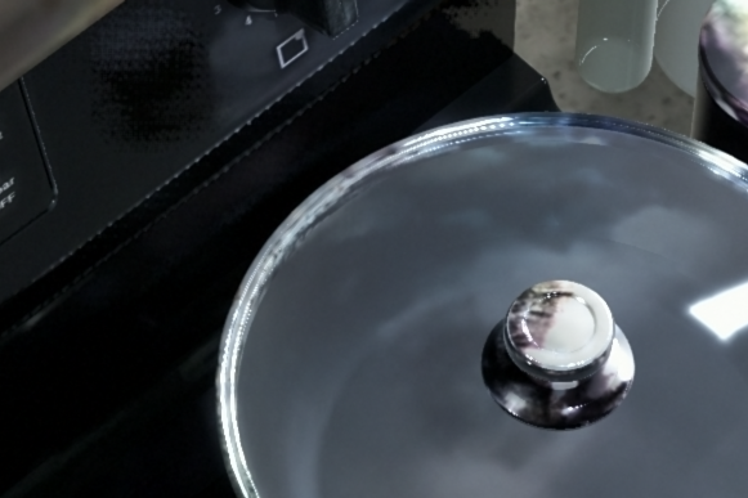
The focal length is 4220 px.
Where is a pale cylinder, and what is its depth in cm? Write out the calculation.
Position in the image: (603, 46)
Opposite edges: (575, 42), (652, 48)
Apparent span = √((652 - 575)² + (48 - 42)²) = 77 px
Physical span ≈ 3.4 cm
Depth = focal length × physical span / apparent span = 4220 × 3.4 / 77 = 186.3 cm
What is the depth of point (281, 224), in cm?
169.3
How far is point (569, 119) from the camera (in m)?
1.73
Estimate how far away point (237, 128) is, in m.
1.62
